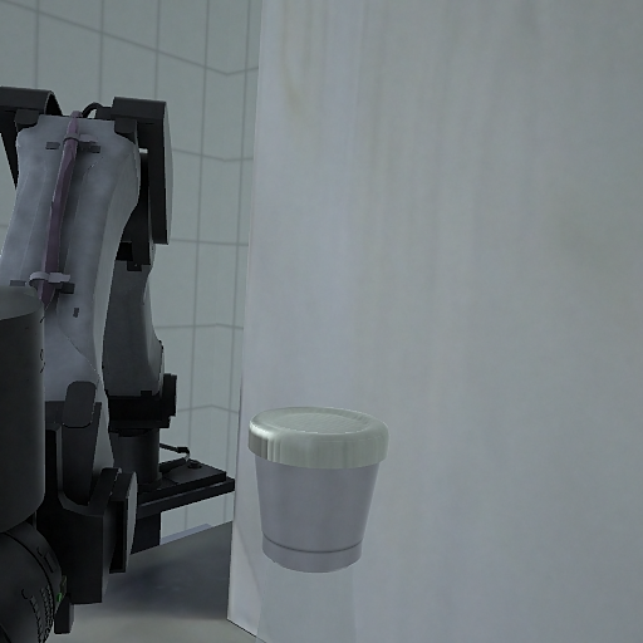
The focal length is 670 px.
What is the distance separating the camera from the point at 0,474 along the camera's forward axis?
175 millimetres

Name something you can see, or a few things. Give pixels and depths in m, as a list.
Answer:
- pale round lid [359, 431]: 0.292 m

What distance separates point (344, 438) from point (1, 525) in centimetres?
14.0

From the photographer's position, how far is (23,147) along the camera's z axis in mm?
357

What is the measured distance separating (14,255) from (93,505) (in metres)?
0.134

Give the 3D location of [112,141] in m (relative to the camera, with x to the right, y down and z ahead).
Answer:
(-0.114, -0.098, 0.366)

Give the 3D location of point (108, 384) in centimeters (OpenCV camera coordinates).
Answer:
(-19.3, 5.8, 61.0)

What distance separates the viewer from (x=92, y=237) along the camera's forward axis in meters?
0.328

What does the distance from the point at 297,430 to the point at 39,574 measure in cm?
12.0

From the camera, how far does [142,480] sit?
676 mm

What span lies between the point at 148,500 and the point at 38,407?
523 millimetres

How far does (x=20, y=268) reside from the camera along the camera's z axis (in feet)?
1.011

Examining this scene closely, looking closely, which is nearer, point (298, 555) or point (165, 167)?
point (298, 555)

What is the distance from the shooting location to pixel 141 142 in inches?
15.33

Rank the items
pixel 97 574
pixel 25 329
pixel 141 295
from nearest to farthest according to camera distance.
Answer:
pixel 25 329
pixel 97 574
pixel 141 295

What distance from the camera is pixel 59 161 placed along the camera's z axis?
351 millimetres

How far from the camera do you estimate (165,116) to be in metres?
0.388

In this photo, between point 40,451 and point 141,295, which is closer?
point 40,451
